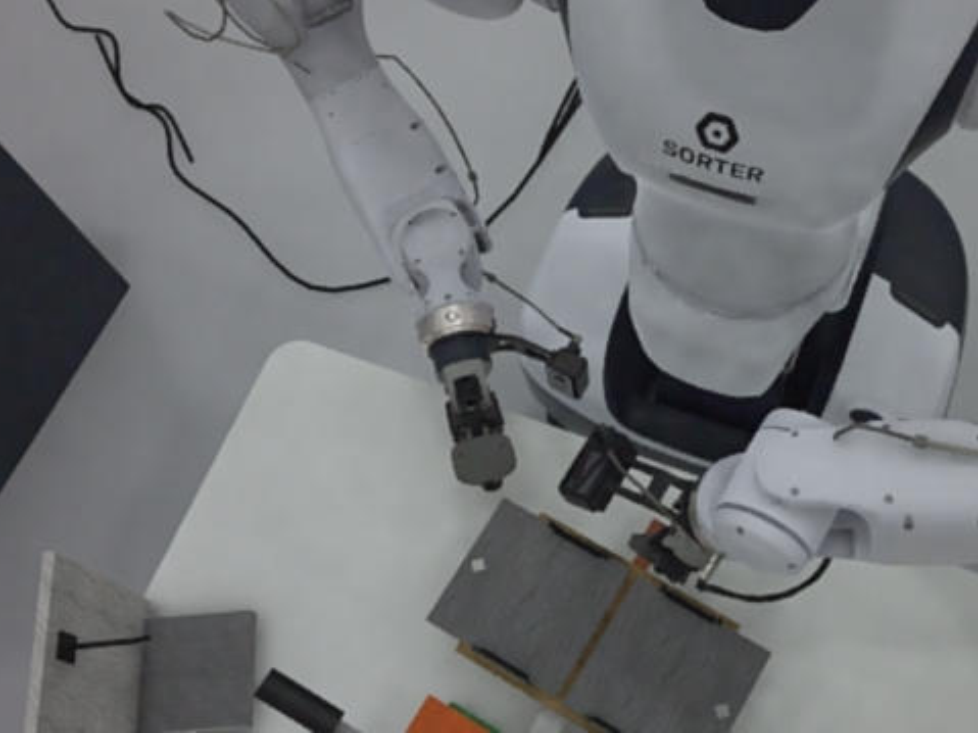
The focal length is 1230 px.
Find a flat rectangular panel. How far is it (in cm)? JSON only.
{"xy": [658, 640], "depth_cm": 113.1}
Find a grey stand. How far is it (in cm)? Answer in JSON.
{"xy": [203, 674], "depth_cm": 118.8}
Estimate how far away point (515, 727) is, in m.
1.182
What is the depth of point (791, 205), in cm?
91.9
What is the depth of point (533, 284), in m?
1.747
